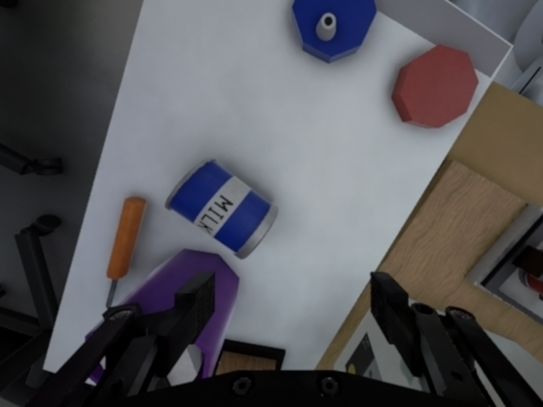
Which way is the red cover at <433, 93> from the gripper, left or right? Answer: right
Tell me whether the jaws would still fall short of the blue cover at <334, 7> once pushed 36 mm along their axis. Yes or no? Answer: Yes.
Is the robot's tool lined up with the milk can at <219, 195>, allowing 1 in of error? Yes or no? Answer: No.
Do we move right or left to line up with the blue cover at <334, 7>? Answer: right
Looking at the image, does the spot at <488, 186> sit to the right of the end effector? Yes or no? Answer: Yes.
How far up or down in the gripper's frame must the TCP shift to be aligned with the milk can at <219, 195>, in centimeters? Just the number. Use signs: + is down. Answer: -4.0
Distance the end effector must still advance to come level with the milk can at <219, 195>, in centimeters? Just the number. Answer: 5.8
